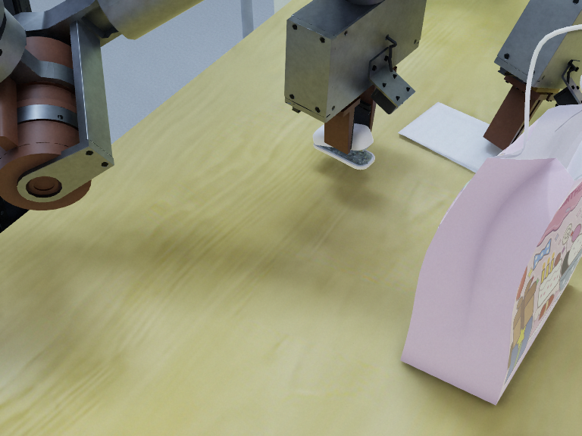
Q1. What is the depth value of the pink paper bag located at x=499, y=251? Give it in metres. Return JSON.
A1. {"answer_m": 0.621}

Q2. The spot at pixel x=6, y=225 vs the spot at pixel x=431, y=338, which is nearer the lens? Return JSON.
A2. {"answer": "spot at pixel x=431, y=338"}

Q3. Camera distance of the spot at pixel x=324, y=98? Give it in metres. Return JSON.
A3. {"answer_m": 0.744}

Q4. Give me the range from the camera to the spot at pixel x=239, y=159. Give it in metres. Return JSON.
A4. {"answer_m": 0.912}

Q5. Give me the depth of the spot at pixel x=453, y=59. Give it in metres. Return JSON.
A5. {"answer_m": 1.039}

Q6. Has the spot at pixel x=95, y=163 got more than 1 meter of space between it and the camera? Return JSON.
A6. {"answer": false}

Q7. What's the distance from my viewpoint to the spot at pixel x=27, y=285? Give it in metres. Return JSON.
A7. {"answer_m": 0.789}

